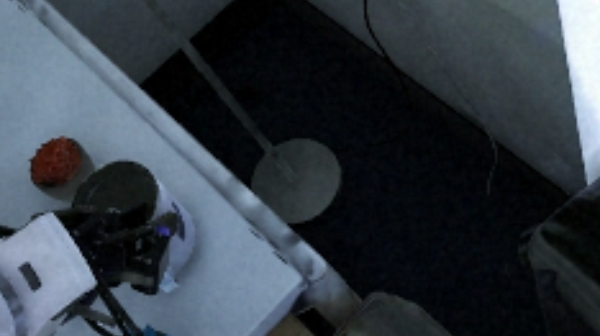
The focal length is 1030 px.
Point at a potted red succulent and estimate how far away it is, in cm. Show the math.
Position in the image: (73, 160)
Edge pixels: (42, 192), (76, 143)
Span in the image = √((76 − 42)² + (192 − 143)²) = 60 px
Actual span ≈ 6.0 cm
Depth = focal length × actual span ÷ span in the image = 1030 × 6.0 ÷ 60 = 103.0 cm
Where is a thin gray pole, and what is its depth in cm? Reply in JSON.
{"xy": [311, 175], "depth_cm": 176.5}
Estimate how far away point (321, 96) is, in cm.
187.2
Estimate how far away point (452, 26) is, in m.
1.371
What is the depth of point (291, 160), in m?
1.795
